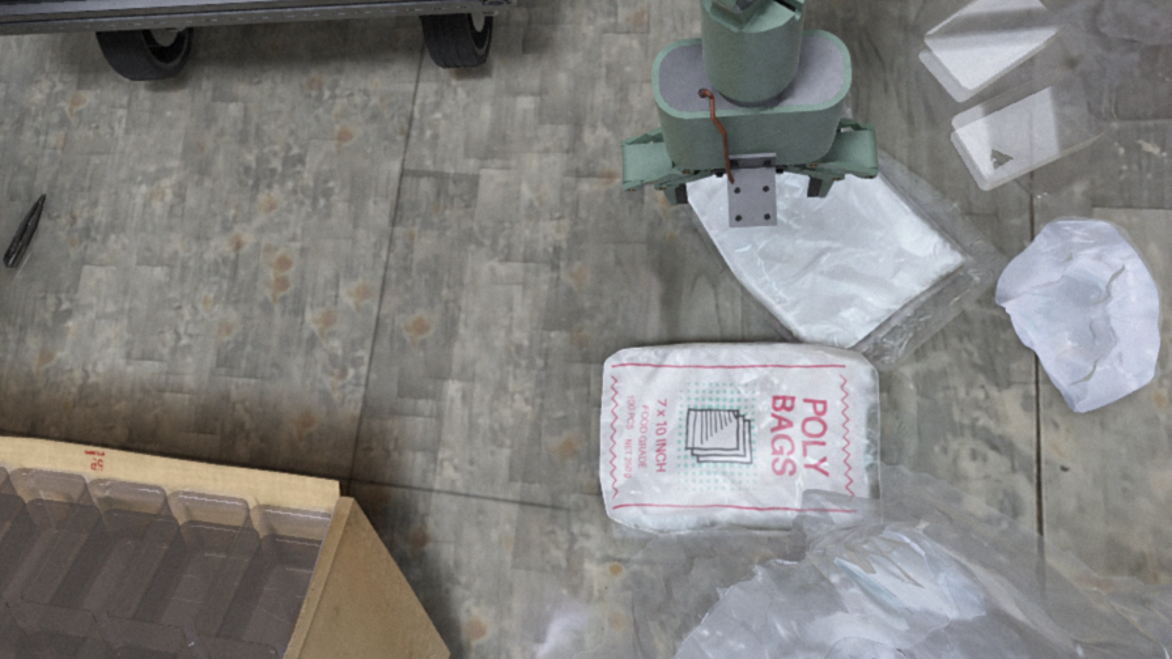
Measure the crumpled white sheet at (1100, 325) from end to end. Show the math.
True size ≈ 15.1 cm
Opposite edges: (1039, 234), (1141, 386)
Size in the image = √((1141 − 1039)² + (386 − 234)²) = 183 px
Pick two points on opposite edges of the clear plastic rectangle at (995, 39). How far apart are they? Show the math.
True size ≈ 7.6 cm
Opposite edges: (968, 2), (1015, 67)
Size in the image = √((1015 − 968)² + (67 − 2)²) = 80 px
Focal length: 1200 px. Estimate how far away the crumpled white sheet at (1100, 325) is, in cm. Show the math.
Depth = focal length × true size ÷ size in the image = 1200 × 15.1 ÷ 183 = 99.0 cm
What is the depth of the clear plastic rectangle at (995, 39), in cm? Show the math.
Depth = focal length × true size ÷ size in the image = 1200 × 7.6 ÷ 80 = 114.0 cm
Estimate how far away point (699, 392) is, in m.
1.11
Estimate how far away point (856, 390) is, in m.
1.07
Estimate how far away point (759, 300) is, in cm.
113.0
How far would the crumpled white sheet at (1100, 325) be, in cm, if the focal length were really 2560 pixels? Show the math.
Depth = focal length × true size ÷ size in the image = 2560 × 15.1 ÷ 183 = 211.2 cm
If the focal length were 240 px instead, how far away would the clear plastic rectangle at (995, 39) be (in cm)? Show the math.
Depth = focal length × true size ÷ size in the image = 240 × 7.6 ÷ 80 = 22.8 cm
